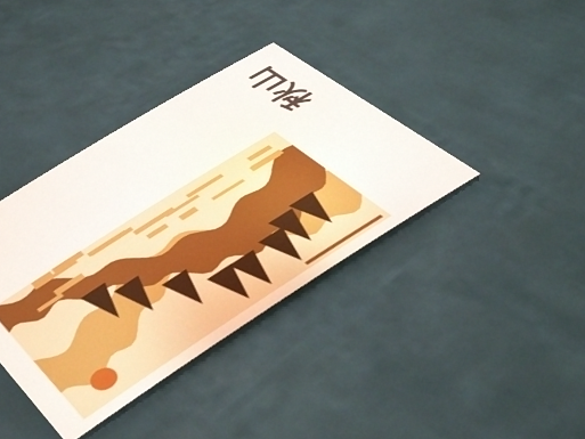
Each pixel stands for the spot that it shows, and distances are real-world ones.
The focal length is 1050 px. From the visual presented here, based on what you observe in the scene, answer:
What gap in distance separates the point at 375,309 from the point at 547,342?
0.150ft

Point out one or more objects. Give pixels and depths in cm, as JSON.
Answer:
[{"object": "white picture card", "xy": [64, 283], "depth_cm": 29.2}]

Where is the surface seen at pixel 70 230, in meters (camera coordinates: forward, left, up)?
(0.306, 0.065, -0.003)

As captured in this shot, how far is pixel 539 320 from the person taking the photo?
0.915 feet

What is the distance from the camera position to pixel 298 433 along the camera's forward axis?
258mm

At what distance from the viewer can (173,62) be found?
0.369 metres

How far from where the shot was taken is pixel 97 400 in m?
0.266

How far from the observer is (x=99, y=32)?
1.261 ft

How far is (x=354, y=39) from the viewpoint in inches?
14.66

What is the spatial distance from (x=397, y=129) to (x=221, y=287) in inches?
3.32

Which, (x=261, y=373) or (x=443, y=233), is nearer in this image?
(x=261, y=373)

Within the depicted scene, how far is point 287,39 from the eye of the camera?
0.375m

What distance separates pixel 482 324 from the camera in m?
0.279

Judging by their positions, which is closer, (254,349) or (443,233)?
(254,349)

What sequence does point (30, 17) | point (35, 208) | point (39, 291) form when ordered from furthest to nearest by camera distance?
point (30, 17) > point (35, 208) > point (39, 291)

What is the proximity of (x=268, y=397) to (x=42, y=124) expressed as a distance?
136 millimetres

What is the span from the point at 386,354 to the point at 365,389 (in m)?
0.012

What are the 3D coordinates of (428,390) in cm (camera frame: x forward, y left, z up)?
(26.5, -3.4, -4.3)
